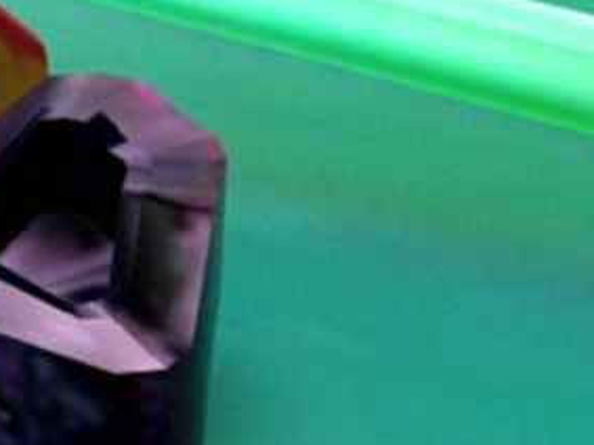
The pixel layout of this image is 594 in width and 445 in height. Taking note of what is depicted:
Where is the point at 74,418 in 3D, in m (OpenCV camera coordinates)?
(-0.030, 0.026, 0.321)

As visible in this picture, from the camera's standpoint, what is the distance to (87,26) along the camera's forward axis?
1.704 feet

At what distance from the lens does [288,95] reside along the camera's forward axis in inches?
19.39

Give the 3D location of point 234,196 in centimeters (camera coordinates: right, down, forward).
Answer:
(-1.2, -0.5, 45.1)

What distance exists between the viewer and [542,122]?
0.487 metres

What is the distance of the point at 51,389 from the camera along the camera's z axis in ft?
1.048

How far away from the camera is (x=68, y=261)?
358mm

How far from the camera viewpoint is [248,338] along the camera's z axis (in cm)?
40.4

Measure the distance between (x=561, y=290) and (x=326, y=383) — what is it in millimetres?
55

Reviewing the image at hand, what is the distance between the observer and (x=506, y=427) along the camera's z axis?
1.256 ft

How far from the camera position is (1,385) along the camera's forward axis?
1.050 ft

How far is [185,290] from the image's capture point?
0.329 m

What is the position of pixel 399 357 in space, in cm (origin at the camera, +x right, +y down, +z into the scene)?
(1.7, 2.3, 40.1)
